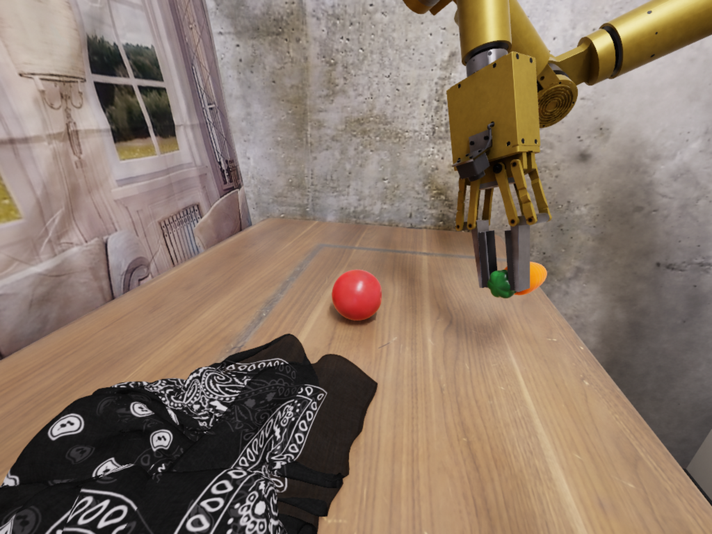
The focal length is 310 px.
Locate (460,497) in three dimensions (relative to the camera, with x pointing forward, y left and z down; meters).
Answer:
(0.250, -0.084, 0.185)

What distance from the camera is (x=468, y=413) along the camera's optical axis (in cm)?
32.6

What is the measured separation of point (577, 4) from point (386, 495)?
1024mm

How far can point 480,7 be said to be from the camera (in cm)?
31.1

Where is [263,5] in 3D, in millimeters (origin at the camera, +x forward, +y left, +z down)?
(825, 245, -695)

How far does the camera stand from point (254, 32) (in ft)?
2.80

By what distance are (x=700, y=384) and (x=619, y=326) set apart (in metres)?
0.33

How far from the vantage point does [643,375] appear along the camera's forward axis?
100.5 centimetres

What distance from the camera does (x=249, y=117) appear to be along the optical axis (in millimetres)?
941

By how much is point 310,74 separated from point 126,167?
550 millimetres

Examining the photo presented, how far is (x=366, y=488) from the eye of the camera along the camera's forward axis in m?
0.26

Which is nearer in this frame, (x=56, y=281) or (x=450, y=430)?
(x=450, y=430)

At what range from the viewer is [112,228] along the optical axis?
1.770 ft

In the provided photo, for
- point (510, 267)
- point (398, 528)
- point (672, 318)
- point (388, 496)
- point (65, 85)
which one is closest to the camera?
point (398, 528)

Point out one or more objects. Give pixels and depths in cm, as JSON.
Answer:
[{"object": "red ball", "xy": [363, 298], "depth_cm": 44.0}]

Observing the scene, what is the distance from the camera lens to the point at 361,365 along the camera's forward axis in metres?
0.39

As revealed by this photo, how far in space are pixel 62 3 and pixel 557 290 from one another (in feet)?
4.04
